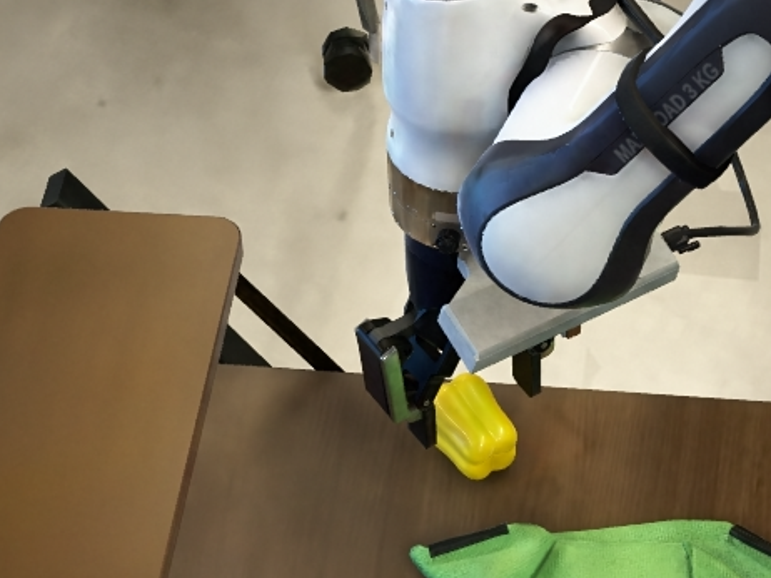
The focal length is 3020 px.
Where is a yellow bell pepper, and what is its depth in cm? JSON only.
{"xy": [458, 403], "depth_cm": 181.9}
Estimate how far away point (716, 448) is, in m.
1.843
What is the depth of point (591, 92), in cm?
152.4
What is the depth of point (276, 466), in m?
1.848
